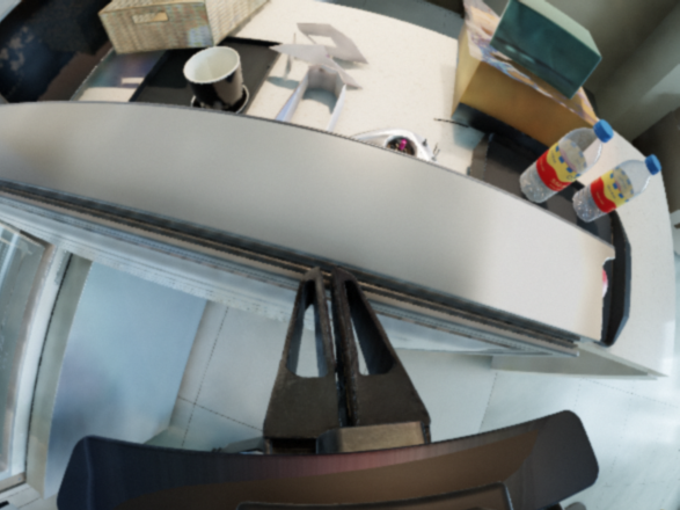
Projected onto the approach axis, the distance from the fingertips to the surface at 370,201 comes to 21 millimeters.
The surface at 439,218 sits 54 millimeters from the gripper's fingertips.
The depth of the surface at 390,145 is 439 millimeters.
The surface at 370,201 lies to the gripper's right.
